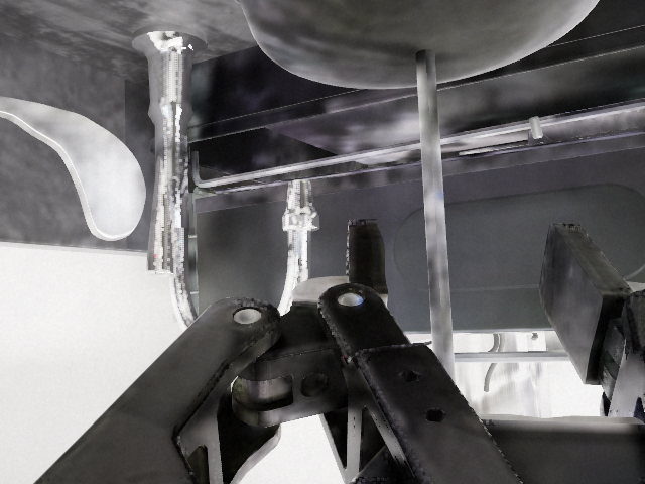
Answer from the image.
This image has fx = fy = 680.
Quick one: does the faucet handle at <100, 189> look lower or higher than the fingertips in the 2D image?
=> Higher
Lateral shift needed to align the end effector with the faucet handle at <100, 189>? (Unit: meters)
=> 0.125 m to the left
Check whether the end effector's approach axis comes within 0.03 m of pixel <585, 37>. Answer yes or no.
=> No
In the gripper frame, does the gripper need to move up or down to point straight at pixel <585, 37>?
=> Up
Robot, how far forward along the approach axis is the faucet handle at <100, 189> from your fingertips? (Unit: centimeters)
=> About 9.7 cm
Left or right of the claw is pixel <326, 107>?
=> Left
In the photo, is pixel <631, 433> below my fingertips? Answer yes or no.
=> Yes
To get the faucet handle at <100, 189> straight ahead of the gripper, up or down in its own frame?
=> Down
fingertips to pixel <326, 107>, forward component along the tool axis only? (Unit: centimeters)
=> About 16.6 cm
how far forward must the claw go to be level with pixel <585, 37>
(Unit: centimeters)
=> About 12.5 cm
